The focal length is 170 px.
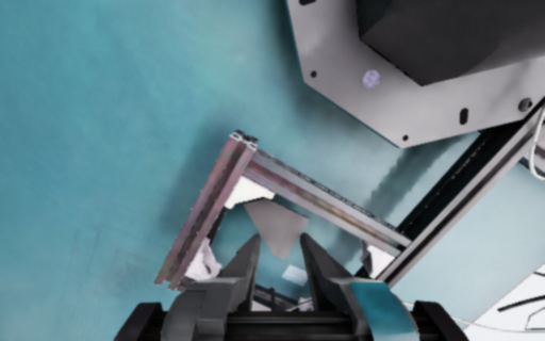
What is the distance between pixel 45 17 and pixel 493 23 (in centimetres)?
27.0

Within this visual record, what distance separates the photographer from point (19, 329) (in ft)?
0.73

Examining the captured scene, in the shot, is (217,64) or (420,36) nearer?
(420,36)

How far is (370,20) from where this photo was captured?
0.307 ft

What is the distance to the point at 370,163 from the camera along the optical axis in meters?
0.17

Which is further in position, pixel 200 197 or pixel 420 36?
pixel 200 197

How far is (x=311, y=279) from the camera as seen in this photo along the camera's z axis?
13.2 centimetres

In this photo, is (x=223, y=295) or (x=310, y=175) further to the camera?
(x=310, y=175)

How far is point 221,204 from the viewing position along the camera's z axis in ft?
0.42

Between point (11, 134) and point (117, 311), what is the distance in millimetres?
219

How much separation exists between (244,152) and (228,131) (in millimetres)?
51

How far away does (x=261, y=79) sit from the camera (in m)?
0.15

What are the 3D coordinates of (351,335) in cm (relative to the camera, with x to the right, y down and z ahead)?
(3.5, 7.2, 7.7)

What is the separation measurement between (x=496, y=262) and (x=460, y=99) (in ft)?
0.74

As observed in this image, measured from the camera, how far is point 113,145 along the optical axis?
0.16 meters

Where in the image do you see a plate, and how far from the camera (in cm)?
(279, 238), 16.1 cm

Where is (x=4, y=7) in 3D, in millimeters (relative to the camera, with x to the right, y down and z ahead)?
(-201, -122, 131)

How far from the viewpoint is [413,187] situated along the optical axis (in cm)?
17.7
